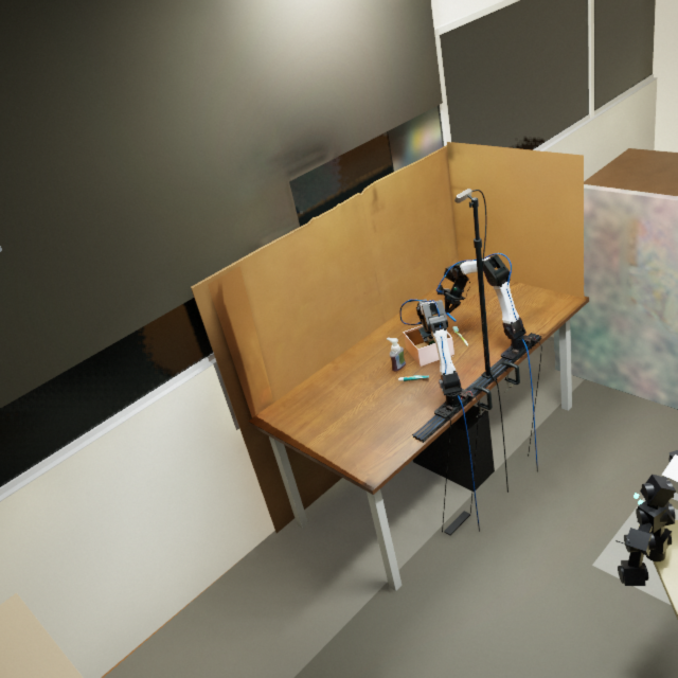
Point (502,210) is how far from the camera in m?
3.8

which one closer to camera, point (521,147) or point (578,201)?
point (578,201)

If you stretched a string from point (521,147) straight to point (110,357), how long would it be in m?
2.9

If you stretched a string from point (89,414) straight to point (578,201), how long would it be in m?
2.4

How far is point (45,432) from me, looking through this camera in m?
2.8

